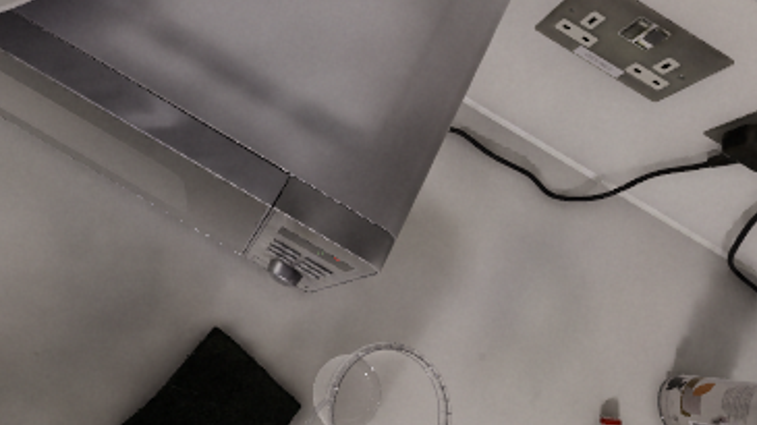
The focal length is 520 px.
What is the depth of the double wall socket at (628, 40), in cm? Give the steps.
Actual span: about 14.6 cm
Endpoints: (562, 0), (697, 82)
Apparent span = sqrt((697 - 562)^2 + (82 - 0)^2) = 158 px
Distance from the camera = focal length * actual span / apparent span = 520 * 14.6 / 158 = 48.1 cm
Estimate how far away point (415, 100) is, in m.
0.356
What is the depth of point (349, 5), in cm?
36.4
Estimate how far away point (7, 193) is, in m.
0.514
